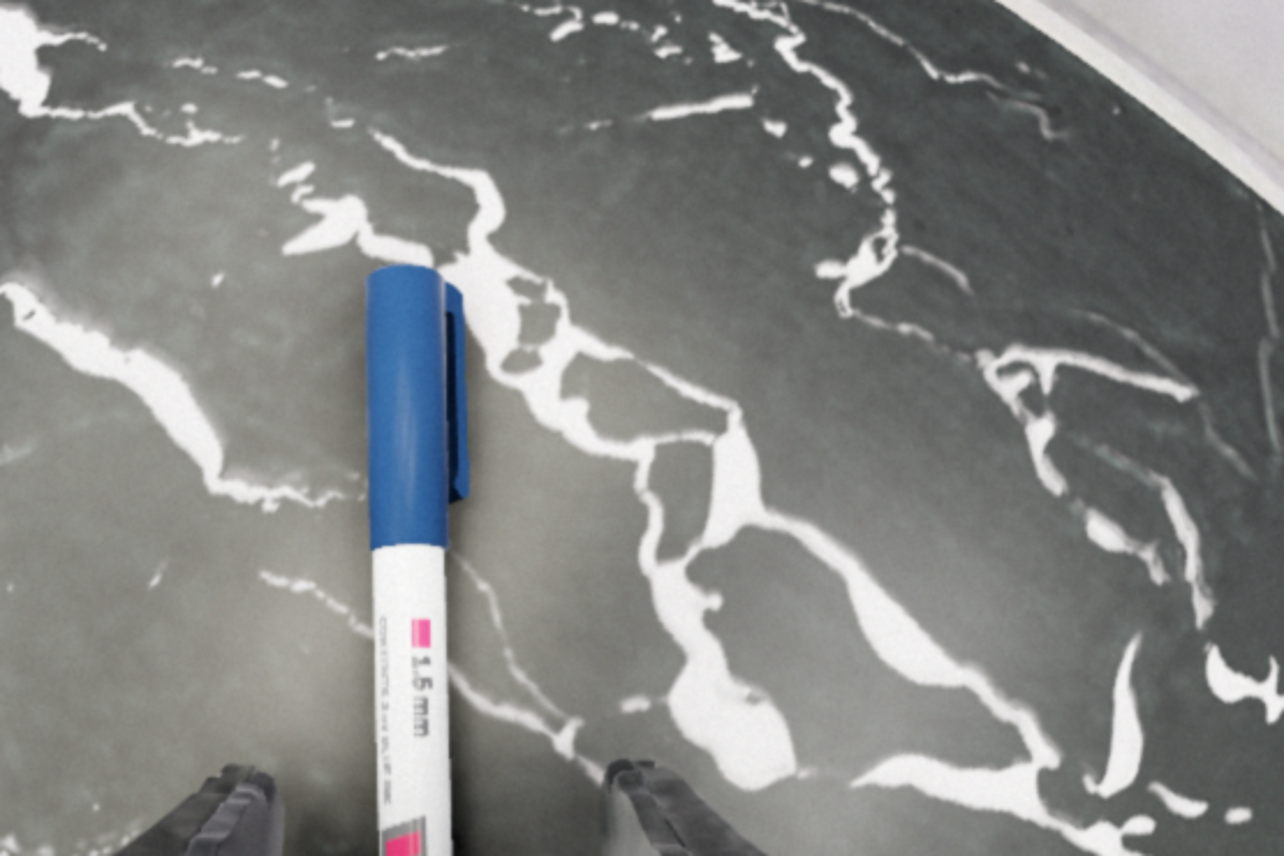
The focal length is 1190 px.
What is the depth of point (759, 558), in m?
0.172
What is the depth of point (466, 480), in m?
0.168
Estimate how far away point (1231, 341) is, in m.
0.182
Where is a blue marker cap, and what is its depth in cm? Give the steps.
Position in the image: (422, 482)
Opposite edges: (414, 263), (419, 545)
Size in pixels = √((419 - 414)² + (545 - 263)²) = 282 px
Real size ≈ 4.1 cm
Distance = focal length × real size / size in pixels = 1190 × 4.1 / 282 = 17.3 cm
